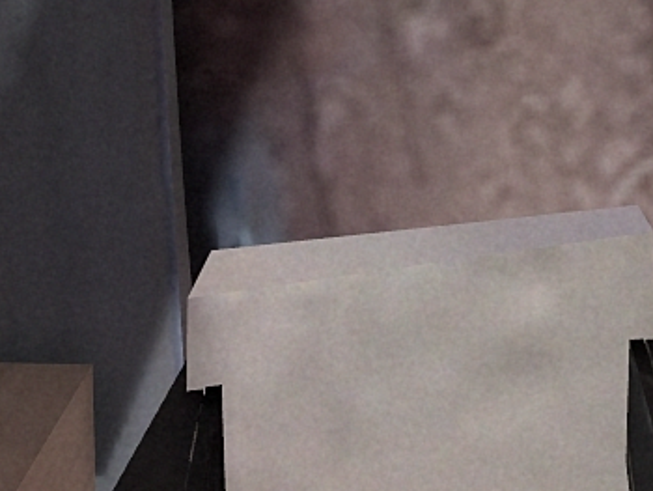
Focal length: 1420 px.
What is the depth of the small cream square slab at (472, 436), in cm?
11.0
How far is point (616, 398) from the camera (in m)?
0.109
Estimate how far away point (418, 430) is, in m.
0.106
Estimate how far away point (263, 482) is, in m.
0.104
